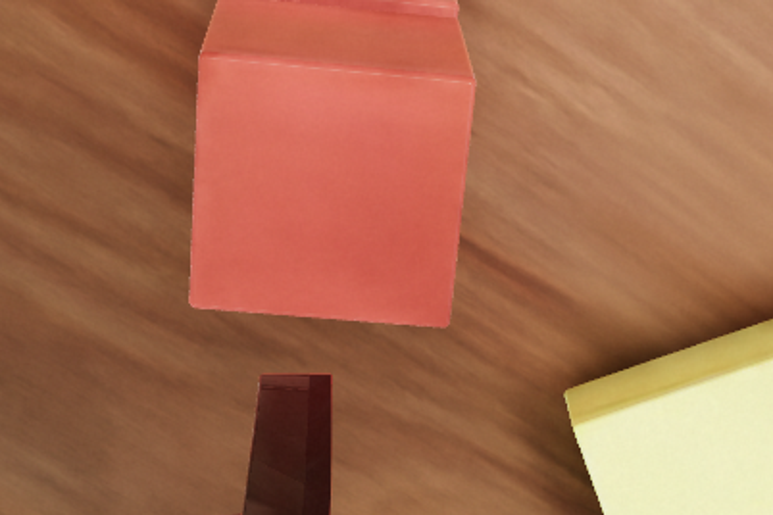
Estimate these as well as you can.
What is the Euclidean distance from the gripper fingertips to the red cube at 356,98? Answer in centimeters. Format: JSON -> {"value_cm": 4.5}
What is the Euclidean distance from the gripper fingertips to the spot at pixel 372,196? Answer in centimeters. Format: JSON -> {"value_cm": 3.7}
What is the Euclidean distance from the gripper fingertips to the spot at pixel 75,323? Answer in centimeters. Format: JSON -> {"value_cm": 10.5}
